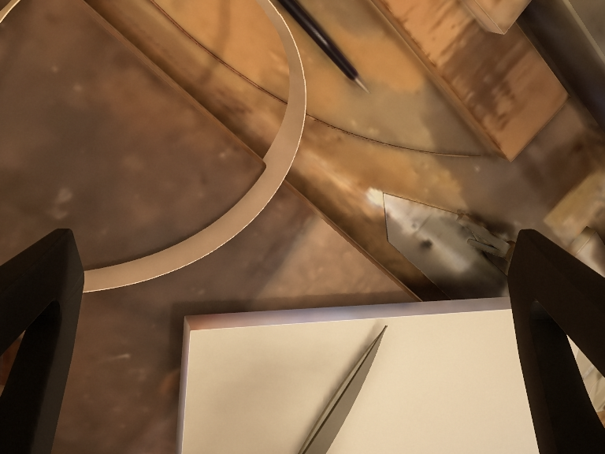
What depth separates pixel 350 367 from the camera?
446mm

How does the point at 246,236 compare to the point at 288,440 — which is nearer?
the point at 246,236

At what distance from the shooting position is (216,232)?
39.2cm

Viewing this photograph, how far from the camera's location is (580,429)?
0.121 meters

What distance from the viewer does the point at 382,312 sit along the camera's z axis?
17.61 inches

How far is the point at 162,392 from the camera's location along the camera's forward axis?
42.6 cm

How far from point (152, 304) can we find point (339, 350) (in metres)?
0.122

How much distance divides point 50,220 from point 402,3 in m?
0.249

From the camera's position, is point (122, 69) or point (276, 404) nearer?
point (122, 69)

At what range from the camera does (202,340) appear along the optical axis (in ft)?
1.315

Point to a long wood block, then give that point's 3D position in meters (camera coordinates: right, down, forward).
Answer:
[491,67], at (0.130, -0.110, 0.473)

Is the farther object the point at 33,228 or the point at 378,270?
the point at 378,270

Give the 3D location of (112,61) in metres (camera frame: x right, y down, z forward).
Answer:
(-0.095, -0.083, 0.345)

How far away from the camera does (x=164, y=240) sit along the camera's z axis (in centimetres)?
38.9

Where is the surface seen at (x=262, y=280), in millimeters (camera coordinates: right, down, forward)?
(-24, 33, 421)

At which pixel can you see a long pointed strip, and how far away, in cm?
(331, 424), 44.7 cm

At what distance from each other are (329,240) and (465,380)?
0.152 metres

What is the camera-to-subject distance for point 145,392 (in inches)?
16.60

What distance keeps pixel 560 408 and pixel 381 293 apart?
1.093 feet

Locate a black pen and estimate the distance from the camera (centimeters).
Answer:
(306, 22), 42.4 centimeters
